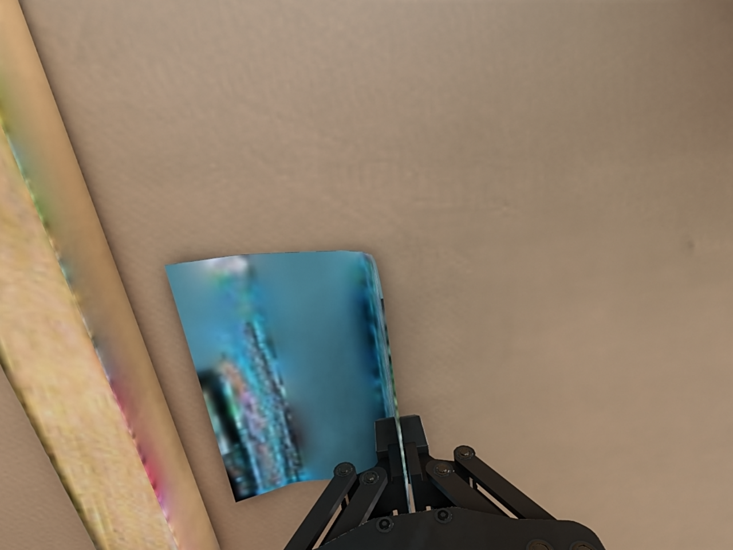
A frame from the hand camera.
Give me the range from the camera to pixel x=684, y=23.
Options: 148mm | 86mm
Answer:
148mm
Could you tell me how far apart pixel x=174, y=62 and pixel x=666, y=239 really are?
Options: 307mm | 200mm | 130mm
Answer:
200mm
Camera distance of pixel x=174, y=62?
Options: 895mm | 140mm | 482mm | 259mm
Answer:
140mm
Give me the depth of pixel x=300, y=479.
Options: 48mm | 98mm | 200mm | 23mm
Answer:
200mm
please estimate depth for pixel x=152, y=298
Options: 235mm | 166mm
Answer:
166mm
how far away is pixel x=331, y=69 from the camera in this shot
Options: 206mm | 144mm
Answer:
144mm
